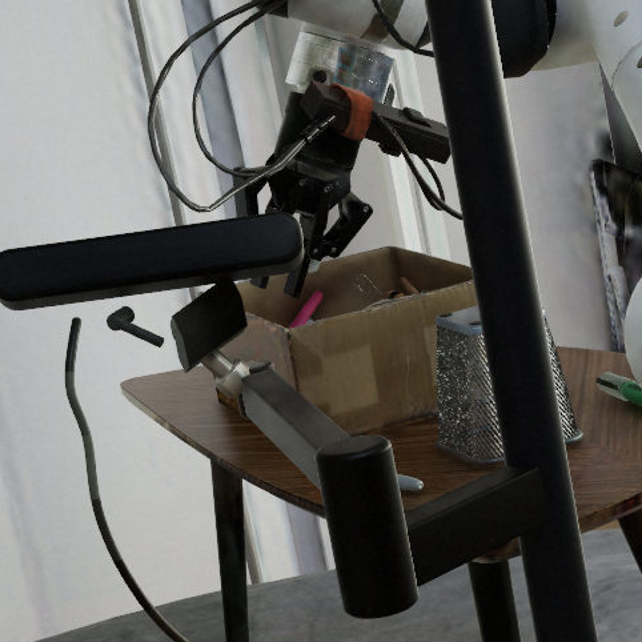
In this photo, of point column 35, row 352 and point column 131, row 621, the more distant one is point column 35, row 352.
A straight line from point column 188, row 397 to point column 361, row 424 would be 29 centimeters long.
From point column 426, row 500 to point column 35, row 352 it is 234 centimeters.
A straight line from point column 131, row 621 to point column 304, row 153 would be 122 centimeters long.
